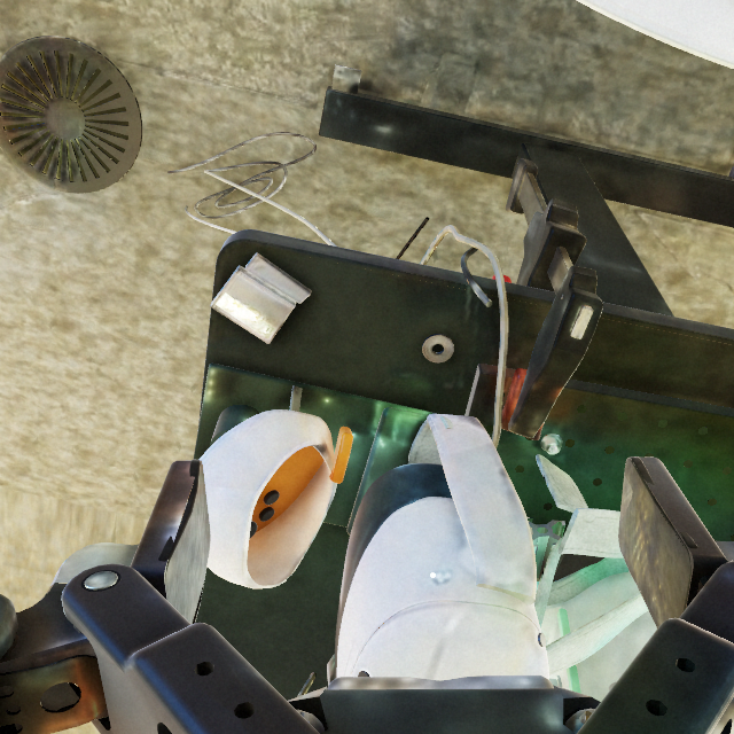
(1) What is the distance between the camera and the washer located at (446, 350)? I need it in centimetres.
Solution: 48.9
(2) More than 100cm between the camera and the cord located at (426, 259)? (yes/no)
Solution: No.
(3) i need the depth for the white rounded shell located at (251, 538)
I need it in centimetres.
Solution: 45.8
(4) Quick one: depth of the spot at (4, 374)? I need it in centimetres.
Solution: 138.0
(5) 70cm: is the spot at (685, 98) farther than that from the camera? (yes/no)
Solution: Yes.
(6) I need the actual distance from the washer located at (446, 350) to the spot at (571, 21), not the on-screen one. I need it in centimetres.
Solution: 76.4
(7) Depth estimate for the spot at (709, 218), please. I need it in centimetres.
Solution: 113.8
